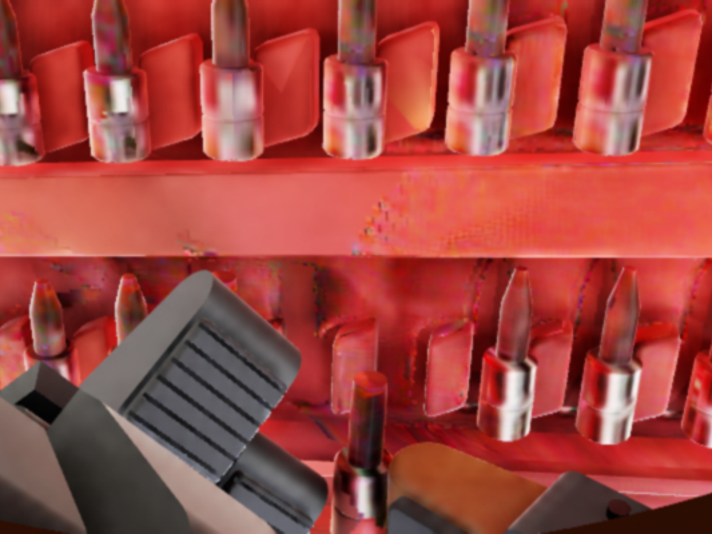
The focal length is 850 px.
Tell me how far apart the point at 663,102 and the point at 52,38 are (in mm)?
122

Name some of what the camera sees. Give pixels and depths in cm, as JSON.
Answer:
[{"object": "bit socket", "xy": [619, 399], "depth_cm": 17.3}]

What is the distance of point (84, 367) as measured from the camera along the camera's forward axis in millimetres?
204

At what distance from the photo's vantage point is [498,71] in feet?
0.492

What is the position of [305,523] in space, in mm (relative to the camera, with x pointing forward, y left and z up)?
(163, 10, -49)

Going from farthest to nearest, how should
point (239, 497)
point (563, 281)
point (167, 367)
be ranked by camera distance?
point (563, 281) → point (239, 497) → point (167, 367)

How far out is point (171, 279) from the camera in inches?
7.73

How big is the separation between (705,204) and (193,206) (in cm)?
10.2

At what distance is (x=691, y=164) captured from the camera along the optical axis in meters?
0.156

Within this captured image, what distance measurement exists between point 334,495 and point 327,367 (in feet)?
0.126

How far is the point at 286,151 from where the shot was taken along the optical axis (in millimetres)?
178

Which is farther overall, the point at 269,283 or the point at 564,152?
the point at 269,283

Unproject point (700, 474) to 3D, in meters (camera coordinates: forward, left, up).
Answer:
(0.180, -0.073, -0.044)

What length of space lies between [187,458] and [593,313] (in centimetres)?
9.1

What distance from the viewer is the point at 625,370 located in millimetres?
171

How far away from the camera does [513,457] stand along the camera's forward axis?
0.189 metres

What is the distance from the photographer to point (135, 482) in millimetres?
63

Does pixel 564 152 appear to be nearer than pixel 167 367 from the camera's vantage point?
No
